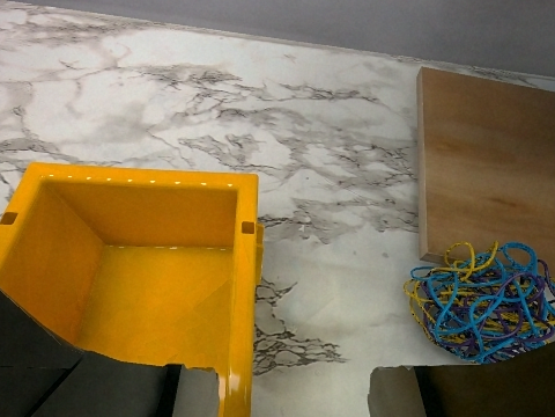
the purple cable at (x=509, y=335) observed depth (m)	0.17
farthest of pixel (x=89, y=36) and the blue cable at (x=427, y=279)	pixel (x=89, y=36)
pixel (x=79, y=143) depth value (m)	0.29
measured depth of pixel (x=228, y=367) (m)	0.13
